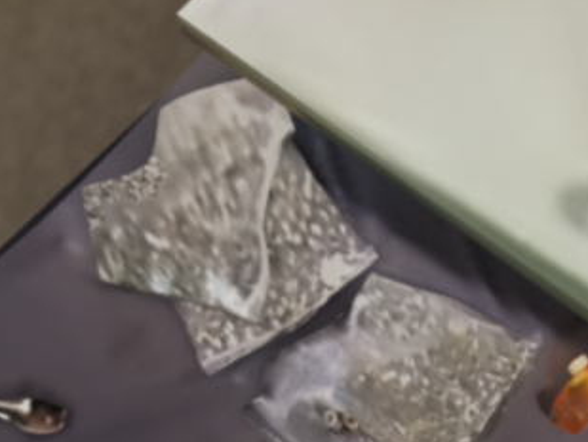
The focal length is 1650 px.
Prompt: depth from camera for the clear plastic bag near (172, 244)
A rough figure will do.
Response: 2.1 meters.

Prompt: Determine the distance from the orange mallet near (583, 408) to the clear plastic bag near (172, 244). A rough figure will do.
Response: 0.6 meters.

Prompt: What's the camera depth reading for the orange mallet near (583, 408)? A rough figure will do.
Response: 2.0 meters.

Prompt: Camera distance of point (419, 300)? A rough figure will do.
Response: 2.1 meters.

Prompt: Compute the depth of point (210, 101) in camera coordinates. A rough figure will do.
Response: 2.2 meters.

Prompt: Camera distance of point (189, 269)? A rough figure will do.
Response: 2.1 meters.

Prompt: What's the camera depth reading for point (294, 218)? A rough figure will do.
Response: 2.1 meters.

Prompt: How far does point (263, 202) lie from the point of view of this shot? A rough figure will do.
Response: 2.1 meters.

